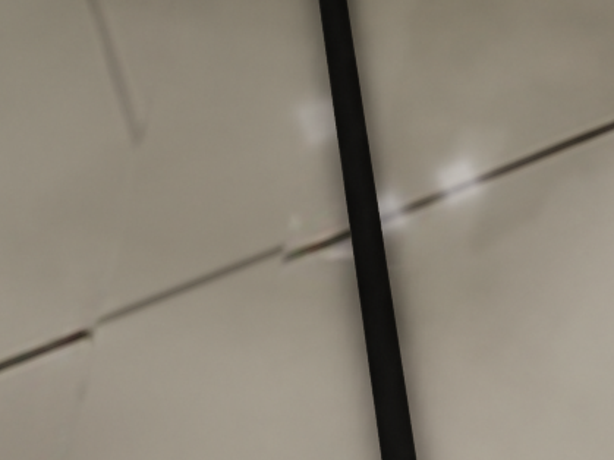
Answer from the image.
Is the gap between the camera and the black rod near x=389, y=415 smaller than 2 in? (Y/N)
N
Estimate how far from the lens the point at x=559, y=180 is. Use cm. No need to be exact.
Approx. 17 cm
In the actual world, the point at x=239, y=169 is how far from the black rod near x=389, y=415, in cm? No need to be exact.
Approx. 10 cm
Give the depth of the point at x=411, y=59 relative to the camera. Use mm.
Approx. 182 mm
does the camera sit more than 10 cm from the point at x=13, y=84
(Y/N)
Y
